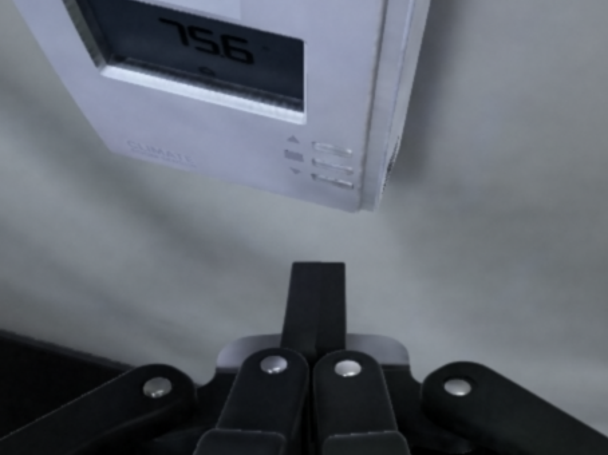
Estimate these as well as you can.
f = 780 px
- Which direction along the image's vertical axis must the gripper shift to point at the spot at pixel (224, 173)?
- Up from the camera's view.
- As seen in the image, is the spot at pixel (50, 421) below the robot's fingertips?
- Yes.
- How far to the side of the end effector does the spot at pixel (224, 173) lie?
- That's 0.028 metres left.
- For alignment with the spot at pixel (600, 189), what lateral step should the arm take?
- 0.079 metres right or so.
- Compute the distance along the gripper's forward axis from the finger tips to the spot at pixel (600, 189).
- Something like 0.050 metres.
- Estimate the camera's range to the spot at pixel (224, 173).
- The camera is 0.218 metres from the spot at pixel (224, 173).
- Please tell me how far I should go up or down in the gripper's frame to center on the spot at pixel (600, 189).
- Move 0.007 metres up.
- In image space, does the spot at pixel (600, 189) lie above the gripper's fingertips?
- Yes.
